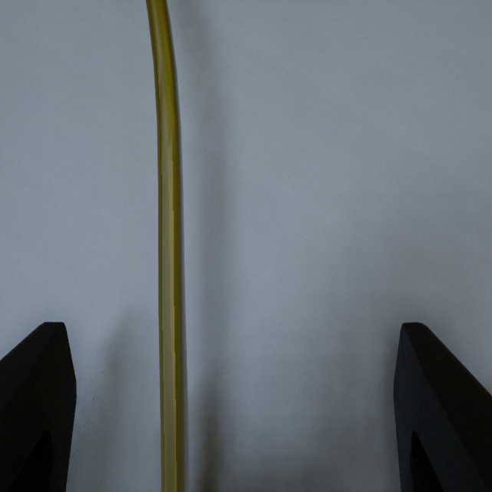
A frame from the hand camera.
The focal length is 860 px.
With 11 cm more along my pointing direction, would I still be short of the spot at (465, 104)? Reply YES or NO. NO
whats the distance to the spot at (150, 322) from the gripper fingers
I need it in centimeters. 3.0
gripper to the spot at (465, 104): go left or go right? right
